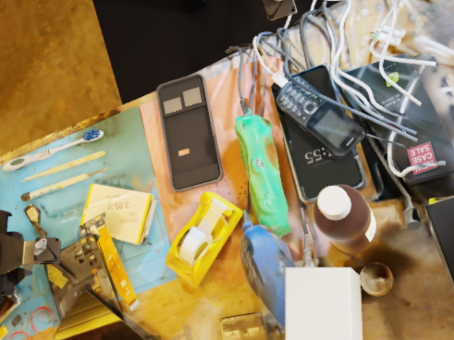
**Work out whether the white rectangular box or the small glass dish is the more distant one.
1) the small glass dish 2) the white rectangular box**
1

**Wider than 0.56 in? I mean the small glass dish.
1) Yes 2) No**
1

